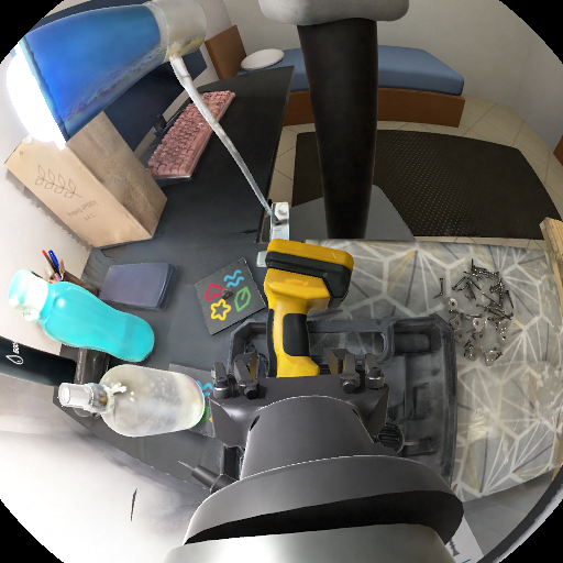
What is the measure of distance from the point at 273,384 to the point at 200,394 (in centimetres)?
19.0

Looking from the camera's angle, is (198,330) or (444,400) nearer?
(444,400)

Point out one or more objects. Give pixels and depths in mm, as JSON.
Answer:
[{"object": "yellow cordless drill", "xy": [294, 348], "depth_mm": 220}, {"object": "frosted bottle", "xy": [156, 411], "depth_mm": 185}, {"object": "brown paper bag", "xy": [111, 180], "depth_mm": 304}, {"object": "turquoise water bottle", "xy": [70, 317], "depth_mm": 189}, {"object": "desk lamp", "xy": [124, 66], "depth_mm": 84}]

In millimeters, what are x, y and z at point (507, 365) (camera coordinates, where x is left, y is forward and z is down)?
(-297, 211, 110)

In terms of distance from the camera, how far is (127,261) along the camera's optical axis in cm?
41.6

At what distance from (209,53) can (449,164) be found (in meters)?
1.823

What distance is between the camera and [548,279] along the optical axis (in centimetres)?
23.0

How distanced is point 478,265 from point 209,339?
398 millimetres

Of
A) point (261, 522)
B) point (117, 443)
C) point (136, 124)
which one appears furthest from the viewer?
point (136, 124)

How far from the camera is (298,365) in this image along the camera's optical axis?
0.702 ft

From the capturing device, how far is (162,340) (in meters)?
0.329

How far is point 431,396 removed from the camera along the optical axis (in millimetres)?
216

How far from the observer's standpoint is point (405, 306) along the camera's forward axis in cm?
27.9

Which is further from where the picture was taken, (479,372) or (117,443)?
(117,443)

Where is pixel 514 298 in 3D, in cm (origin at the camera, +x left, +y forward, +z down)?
(-33.7, 24.1, 2.5)

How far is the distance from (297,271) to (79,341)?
0.843 feet

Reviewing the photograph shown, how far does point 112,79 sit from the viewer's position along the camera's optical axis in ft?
0.279

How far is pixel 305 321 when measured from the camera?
9.26 inches
